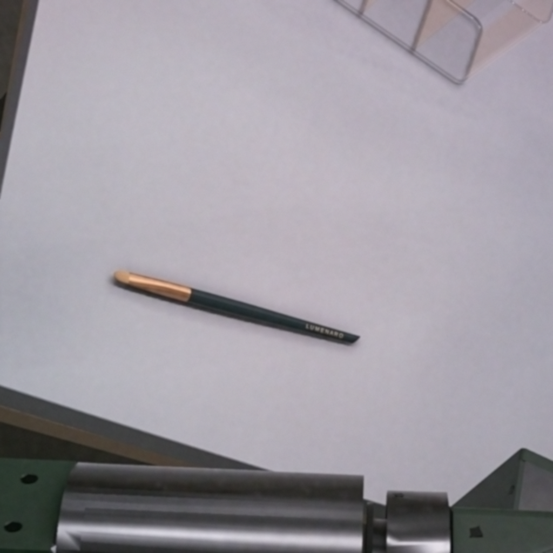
Distance of the point at x=33, y=160 from the lens, in centimeters? No need to be exact. Answer: 86
More than 200 cm between the camera and the point at x=202, y=312? Answer: no
If you stretched a string from the point at x=33, y=160 straight to the point at x=244, y=470, how long would it be, in centimeters? No need to be exact. Answer: 40
